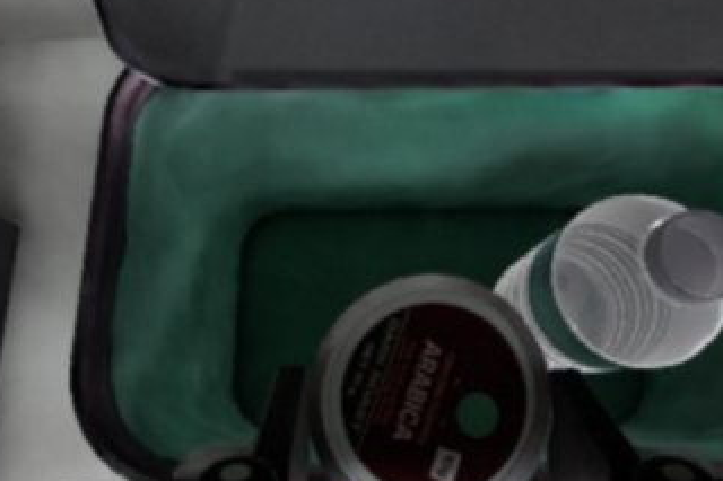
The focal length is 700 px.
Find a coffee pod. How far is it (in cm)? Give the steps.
Location: (394, 375)
Opposite edges: (307, 390), (550, 390)
Size in pixels = 550 - 307 = 243 px
Physical size: about 5.1 cm
Distance = focal length * physical size / size in pixels = 700 * 5.1 / 243 = 14.7 cm
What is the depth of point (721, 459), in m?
0.195
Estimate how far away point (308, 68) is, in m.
0.212
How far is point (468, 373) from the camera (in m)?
0.147
